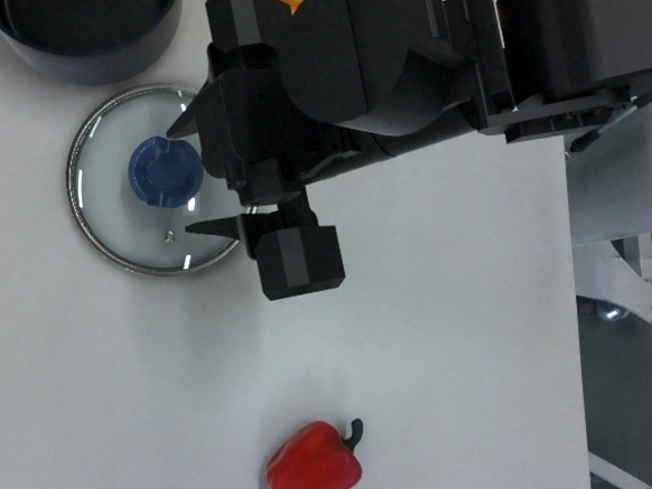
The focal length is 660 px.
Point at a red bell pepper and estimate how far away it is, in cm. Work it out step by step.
Position in the image: (309, 479)
Edges: (265, 479), (353, 450)
Span in the image = √((353 − 265)² + (479 − 450)²) = 93 px
Real span ≈ 7.8 cm
Distance from the camera = focal length × real span ÷ span in the image = 660 × 7.8 ÷ 93 = 55.4 cm
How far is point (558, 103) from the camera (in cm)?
28.7
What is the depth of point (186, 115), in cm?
43.5
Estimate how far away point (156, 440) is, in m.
0.578
